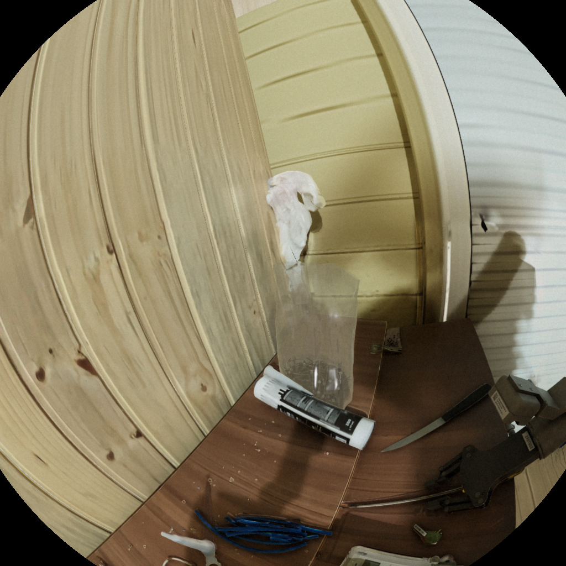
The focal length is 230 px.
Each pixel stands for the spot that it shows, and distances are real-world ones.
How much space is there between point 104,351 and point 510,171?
3.130 feet

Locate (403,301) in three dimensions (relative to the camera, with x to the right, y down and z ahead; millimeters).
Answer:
(377, 58, 662)

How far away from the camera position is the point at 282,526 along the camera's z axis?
17.9 cm

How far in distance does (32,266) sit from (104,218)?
122 millimetres

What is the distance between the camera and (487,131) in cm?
35.4

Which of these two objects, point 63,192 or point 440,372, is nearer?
point 63,192

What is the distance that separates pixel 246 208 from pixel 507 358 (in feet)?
3.291

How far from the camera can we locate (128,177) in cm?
27.3

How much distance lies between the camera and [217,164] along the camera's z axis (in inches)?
17.51

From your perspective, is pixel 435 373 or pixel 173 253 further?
pixel 435 373

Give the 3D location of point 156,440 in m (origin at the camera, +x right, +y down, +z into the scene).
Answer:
(-0.213, 0.266, 0.290)

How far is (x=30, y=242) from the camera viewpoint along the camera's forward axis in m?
0.153

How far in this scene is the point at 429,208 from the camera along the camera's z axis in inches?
19.41

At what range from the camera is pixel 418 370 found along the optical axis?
0.418 meters

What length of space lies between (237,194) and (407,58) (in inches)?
23.33

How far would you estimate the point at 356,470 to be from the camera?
26.4cm

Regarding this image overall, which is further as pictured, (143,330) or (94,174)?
(143,330)
